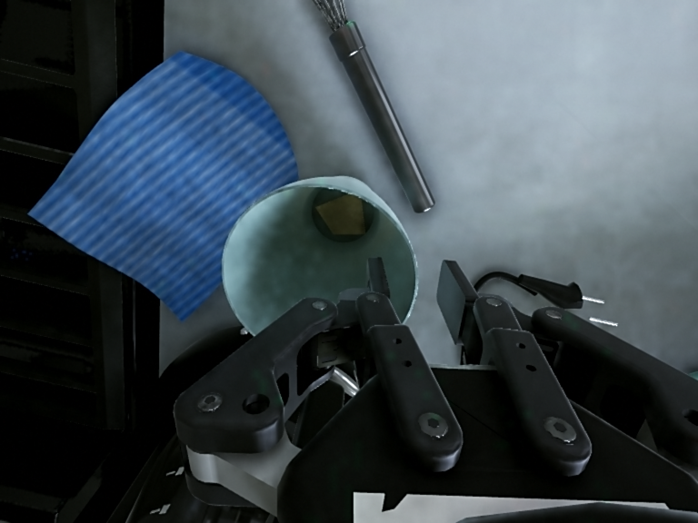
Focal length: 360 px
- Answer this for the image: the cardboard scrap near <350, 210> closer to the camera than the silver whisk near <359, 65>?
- no
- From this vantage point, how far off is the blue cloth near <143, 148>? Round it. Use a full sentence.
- In camera coordinates, the blue cloth near <143, 148> has a depth of 24 cm.
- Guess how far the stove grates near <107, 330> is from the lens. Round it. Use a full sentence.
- The estimated depth of the stove grates near <107, 330> from the camera is 30 cm.
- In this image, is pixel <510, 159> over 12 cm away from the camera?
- yes
